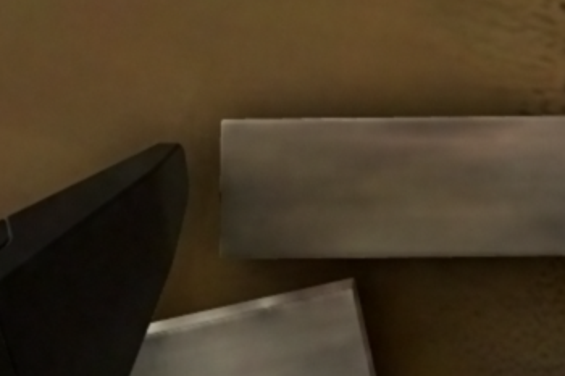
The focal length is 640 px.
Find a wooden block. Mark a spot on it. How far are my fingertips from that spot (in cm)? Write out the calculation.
Where the fingertips would meet: at (429, 171), depth ≈ 11.4 cm
Wooden block: at (325, 163), depth ≈ 11.2 cm
Ahead = object depth - fingertip depth = 11.2 - 11.4 = -0.2 cm
Right of the fingertips ≈ -1.8 cm
Down from the fingertips ≈ -0.1 cm
Total distance = sqrt(ahead^2 + right^2 + down^2) = sqrt((-0.2)^2 + (-1.8)^2 + (-0.1)^2) = 1.8 cm
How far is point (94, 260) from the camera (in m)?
0.081
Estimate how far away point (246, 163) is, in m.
0.113
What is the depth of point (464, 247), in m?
0.111
